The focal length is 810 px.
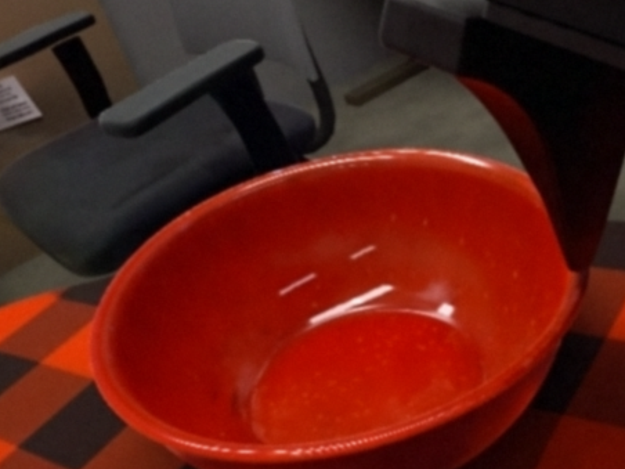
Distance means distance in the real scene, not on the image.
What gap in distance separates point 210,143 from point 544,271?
3.639 ft

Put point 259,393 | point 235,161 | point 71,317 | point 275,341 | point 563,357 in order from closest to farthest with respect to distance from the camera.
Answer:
point 563,357, point 259,393, point 275,341, point 71,317, point 235,161

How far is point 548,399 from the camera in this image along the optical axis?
270 millimetres

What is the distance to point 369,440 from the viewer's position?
0.661 feet

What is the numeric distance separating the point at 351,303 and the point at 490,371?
7.2 centimetres

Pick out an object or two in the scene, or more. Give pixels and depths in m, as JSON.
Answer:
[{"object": "red bowl", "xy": [344, 328], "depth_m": 0.329}]

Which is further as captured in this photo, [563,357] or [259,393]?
[259,393]

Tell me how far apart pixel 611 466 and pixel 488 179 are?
0.383ft

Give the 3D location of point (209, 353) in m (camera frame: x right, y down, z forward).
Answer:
(-0.038, 0.045, 0.314)

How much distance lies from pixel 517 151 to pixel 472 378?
0.119m

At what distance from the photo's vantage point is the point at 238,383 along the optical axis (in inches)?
12.23

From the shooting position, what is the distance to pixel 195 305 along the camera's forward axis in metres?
0.318

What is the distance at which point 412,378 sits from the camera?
0.972ft

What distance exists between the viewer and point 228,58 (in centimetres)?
99.2

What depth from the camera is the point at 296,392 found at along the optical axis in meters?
0.304

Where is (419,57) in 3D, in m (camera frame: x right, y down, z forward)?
(0.020, -0.033, 0.148)

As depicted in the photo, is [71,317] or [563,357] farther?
[71,317]

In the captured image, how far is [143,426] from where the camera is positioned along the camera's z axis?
225mm
